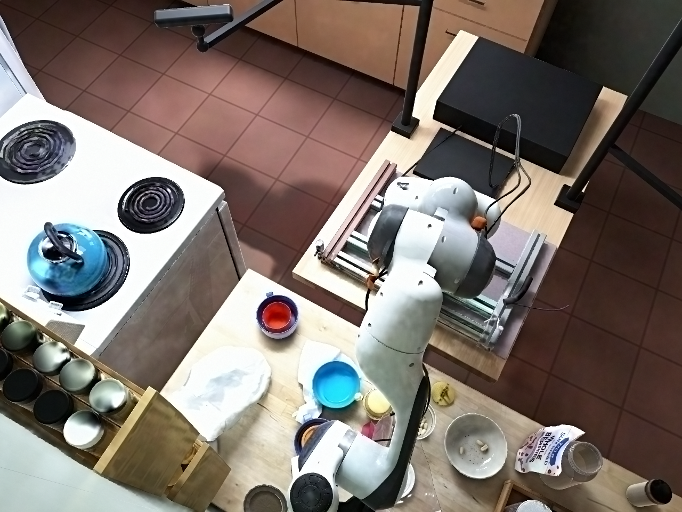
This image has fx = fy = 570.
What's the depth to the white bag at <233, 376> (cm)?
131 cm
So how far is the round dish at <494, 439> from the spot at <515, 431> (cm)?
7 cm
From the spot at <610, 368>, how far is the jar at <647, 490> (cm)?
125 cm
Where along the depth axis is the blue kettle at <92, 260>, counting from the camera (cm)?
144 cm
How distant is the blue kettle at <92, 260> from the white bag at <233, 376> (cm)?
49 cm
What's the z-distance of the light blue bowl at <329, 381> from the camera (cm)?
140 cm
